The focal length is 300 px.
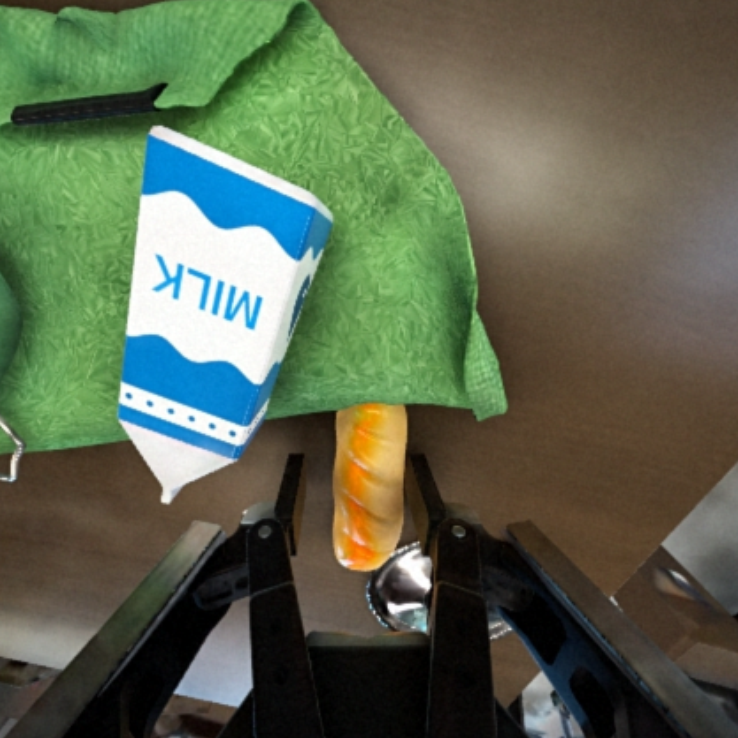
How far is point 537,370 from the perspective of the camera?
0.128 m

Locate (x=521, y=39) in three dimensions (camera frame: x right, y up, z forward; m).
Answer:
(0.042, 0.093, 0.093)

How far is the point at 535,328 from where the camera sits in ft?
0.401

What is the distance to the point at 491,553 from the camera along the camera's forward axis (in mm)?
97

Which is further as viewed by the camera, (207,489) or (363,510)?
(207,489)

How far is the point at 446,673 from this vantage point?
60 mm

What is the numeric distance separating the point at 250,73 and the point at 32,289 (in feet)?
0.367

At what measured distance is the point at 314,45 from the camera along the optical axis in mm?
90

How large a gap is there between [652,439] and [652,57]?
13.4 centimetres

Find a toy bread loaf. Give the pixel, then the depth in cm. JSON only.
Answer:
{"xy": [381, 473], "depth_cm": 11.5}

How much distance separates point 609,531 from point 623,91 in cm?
18.1

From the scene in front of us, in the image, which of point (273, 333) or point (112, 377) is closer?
point (273, 333)

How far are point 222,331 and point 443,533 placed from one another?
9.0cm

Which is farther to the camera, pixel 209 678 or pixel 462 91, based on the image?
pixel 209 678

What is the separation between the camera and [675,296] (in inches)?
4.71

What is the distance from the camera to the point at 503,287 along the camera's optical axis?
0.382ft

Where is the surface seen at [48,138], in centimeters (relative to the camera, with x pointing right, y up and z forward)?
(-10.9, 7.7, 9.3)

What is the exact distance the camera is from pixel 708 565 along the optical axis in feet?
3.829
